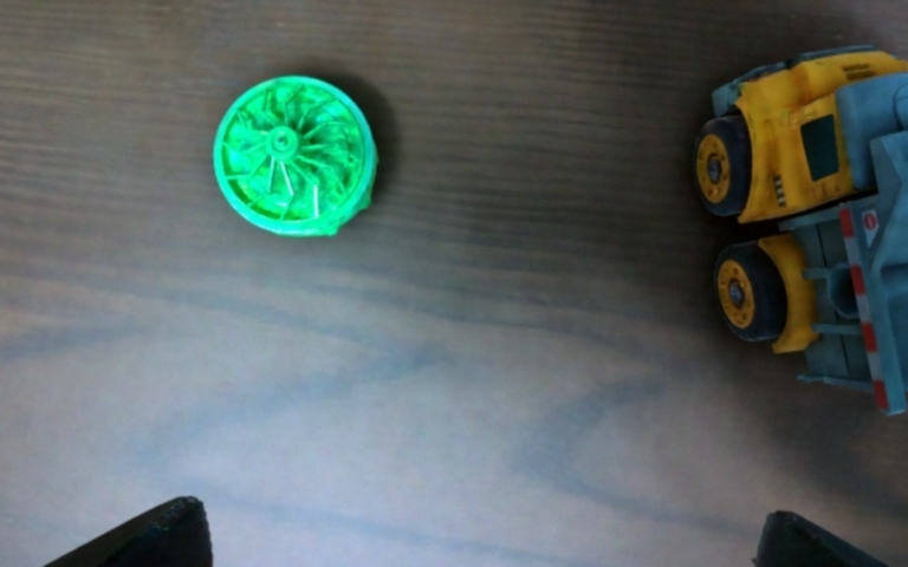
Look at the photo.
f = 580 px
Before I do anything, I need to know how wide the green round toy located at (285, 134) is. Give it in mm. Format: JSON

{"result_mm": 52}

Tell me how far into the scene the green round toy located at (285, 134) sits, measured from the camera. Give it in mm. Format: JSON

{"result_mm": 172}

